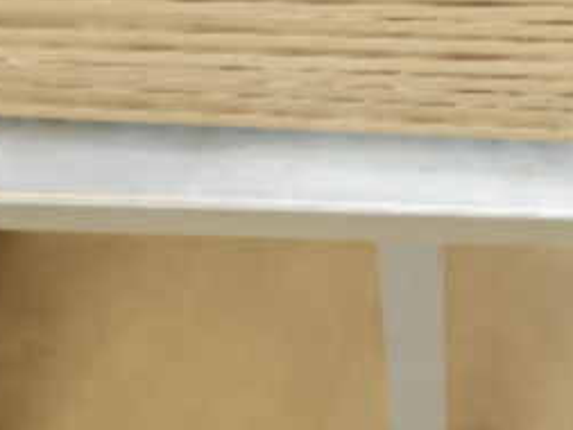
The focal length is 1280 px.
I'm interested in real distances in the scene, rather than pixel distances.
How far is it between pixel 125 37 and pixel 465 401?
0.871m

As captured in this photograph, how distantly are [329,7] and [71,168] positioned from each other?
0.168 meters

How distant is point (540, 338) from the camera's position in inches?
58.64

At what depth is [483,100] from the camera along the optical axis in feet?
2.184

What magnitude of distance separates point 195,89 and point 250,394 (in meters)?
0.829

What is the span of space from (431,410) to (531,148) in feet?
1.140

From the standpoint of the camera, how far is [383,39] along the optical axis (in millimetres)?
652

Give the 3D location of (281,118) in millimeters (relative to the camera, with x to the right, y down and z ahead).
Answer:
(-2, -52, 693)

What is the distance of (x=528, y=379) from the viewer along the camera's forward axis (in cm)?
145.3

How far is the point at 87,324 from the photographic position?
61.75 inches

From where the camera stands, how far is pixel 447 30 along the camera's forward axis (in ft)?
2.114

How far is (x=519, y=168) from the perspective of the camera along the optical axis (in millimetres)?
665

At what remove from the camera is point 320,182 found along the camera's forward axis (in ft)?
2.207

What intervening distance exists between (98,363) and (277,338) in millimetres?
213

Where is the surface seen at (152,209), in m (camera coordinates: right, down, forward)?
(-0.070, -0.003, 0.677)

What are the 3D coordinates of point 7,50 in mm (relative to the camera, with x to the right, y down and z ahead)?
(-149, -88, 691)

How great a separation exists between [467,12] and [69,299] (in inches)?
41.31

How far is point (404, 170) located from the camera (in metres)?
0.672
